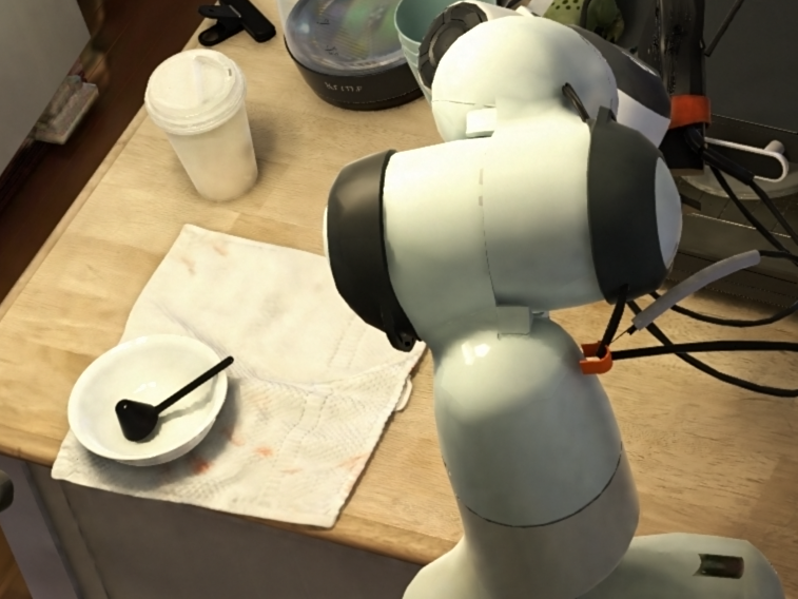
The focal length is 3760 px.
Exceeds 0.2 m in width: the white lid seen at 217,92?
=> No
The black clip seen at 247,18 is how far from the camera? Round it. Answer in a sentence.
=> Its depth is about 3.5 m.
